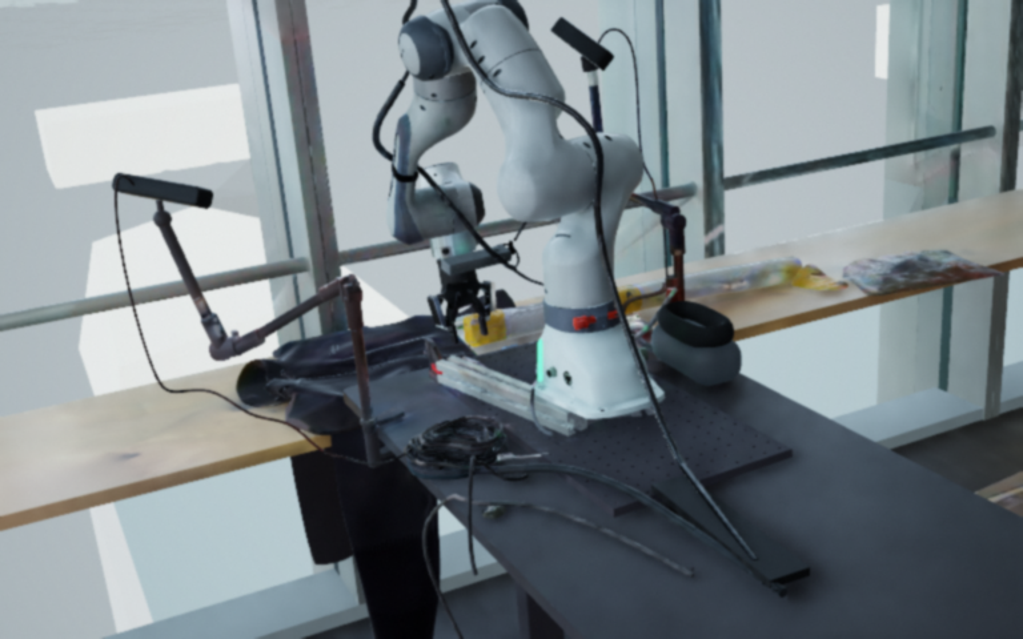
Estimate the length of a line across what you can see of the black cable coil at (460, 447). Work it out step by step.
Real size ≈ 15.8 cm
Opposite edges: (407, 463), (504, 434)
Size in the image = √((504 − 407)² + (463 − 434)²) = 101 px
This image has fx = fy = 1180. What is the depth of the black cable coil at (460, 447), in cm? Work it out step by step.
Depth = focal length × real size / size in the image = 1180 × 15.8 / 101 = 184.6 cm
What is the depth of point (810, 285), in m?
2.69
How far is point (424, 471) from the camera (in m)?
1.74
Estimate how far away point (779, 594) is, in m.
1.37
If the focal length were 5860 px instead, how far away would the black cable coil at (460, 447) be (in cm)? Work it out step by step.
Depth = focal length × real size / size in the image = 5860 × 15.8 / 101 = 916.7 cm
